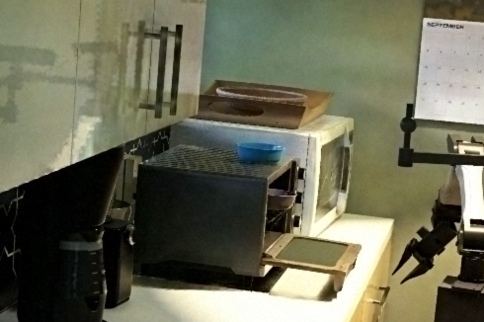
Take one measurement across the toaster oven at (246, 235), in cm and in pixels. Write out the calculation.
Real size ≈ 30.3 cm
Edge pixels: (241, 289), (254, 163)
Size in the image = √((254 − 241)² + (289 − 163)²) = 127 px
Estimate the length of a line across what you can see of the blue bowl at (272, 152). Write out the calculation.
Real size ≈ 10.4 cm
Edge pixels: (238, 151), (282, 155)
Size in the image = √((282 − 238)² + (155 − 151)²) = 44 px
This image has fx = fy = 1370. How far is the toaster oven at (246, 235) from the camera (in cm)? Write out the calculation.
Depth = focal length × real size / size in the image = 1370 × 30.3 / 127 = 326.9 cm
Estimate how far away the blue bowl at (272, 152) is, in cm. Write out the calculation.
Depth = focal length × real size / size in the image = 1370 × 10.4 / 44 = 323.8 cm
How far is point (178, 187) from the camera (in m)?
3.053
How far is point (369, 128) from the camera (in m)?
4.110
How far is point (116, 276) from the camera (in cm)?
278.0
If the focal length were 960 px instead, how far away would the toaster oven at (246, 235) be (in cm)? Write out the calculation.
Depth = focal length × real size / size in the image = 960 × 30.3 / 127 = 229.0 cm
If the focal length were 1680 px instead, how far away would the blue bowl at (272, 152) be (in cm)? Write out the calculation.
Depth = focal length × real size / size in the image = 1680 × 10.4 / 44 = 397.1 cm
